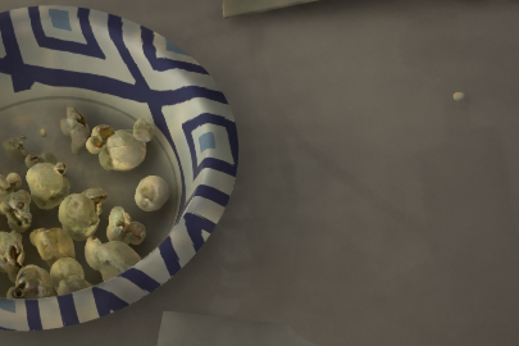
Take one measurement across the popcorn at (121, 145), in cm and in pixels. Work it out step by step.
True size ≈ 1.6 cm
Edges: (119, 130), (125, 170)
Apparent size = sqrt((125 - 119)^2 + (170 - 130)^2) = 40 px
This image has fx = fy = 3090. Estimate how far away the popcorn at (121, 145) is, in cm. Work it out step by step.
Depth = focal length * true size / apparent size = 3090 * 1.6 / 40 = 123.6 cm
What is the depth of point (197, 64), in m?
1.180
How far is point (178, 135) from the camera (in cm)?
118.1
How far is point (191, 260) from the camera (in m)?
1.166
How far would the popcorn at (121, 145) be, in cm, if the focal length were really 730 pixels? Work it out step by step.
Depth = focal length * true size / apparent size = 730 * 1.6 / 40 = 29.2 cm
